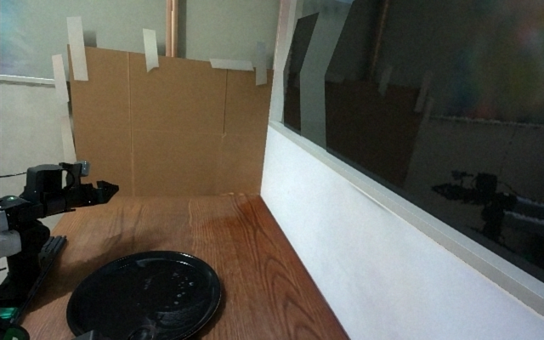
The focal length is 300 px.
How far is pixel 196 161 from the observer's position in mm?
1385

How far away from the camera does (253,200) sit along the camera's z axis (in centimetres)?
146.6

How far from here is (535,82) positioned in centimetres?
40.4

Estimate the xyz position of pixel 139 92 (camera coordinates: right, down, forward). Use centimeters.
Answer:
(-53.2, -31.3, 122.7)

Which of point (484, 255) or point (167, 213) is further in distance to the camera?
point (167, 213)

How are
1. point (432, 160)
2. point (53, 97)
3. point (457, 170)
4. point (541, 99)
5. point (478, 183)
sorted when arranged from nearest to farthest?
point (541, 99)
point (478, 183)
point (457, 170)
point (432, 160)
point (53, 97)

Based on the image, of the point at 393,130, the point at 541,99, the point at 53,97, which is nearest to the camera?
the point at 541,99

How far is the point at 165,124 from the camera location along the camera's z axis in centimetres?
129.5

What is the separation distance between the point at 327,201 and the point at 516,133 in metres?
0.50

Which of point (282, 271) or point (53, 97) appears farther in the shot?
point (53, 97)

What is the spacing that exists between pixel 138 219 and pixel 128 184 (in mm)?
236

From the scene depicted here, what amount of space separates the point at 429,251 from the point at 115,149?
1.21m

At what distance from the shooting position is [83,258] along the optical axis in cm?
91.2

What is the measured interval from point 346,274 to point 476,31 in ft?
1.89

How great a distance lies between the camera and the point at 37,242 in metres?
0.75

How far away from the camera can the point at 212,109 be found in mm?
1330

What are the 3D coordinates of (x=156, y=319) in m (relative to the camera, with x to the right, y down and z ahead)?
(-0.275, 0.356, 0.728)

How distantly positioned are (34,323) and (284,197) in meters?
0.81

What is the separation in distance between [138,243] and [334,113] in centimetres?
76.2

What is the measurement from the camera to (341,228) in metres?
0.79

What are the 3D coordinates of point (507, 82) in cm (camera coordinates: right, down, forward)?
(33.7, -12.6, 43.8)

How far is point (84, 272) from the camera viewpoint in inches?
33.73

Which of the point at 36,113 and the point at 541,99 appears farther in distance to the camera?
the point at 36,113
